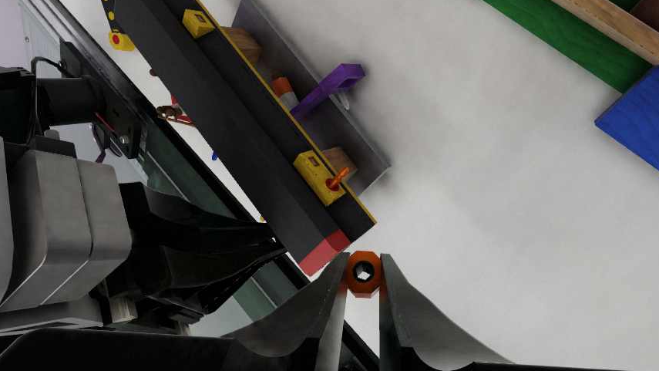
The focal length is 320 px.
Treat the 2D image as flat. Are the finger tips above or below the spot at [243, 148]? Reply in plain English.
In the 2D image, the finger tips are below the spot at [243, 148].
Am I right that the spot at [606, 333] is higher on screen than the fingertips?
No.
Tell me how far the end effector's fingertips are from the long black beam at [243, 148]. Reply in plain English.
From the fingertips, the distance to the long black beam at [243, 148] comes to 0.125 m.
